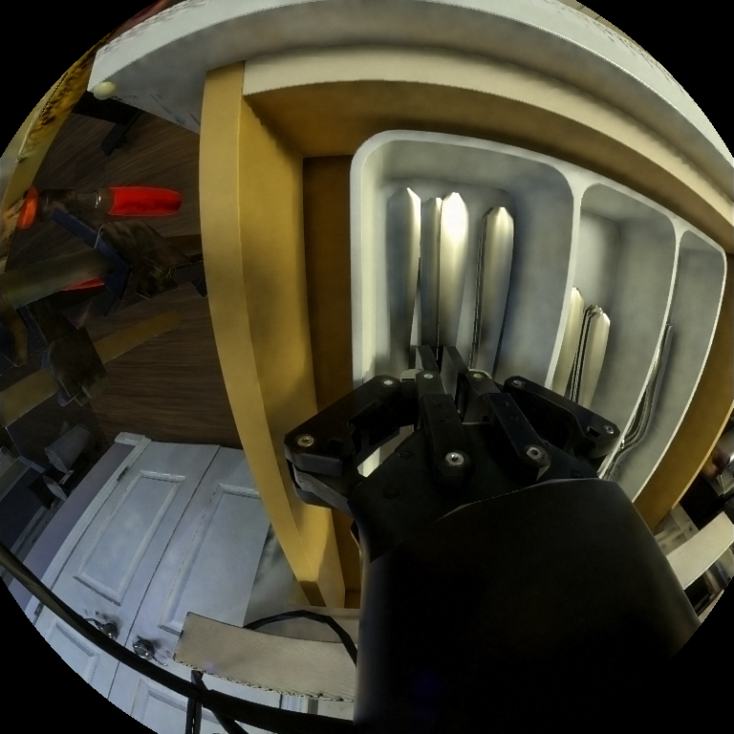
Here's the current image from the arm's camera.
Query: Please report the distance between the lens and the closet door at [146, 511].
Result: 0.78 m
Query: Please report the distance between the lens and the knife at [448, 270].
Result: 0.15 m
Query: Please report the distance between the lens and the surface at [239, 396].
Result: 0.10 m
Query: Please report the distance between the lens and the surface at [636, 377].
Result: 0.14 m
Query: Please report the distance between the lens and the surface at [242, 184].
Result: 0.07 m
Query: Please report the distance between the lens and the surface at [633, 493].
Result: 0.19 m
